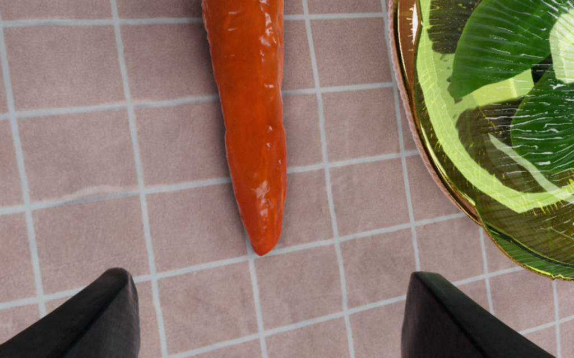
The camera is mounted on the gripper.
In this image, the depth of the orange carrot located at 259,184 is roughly 0.237 metres.
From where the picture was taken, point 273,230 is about 0.248 metres away.
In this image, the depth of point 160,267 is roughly 0.241 metres.
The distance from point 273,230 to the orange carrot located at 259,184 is 0.025 metres.
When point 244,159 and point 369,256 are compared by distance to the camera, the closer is point 244,159.
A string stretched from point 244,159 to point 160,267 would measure 0.063 metres.
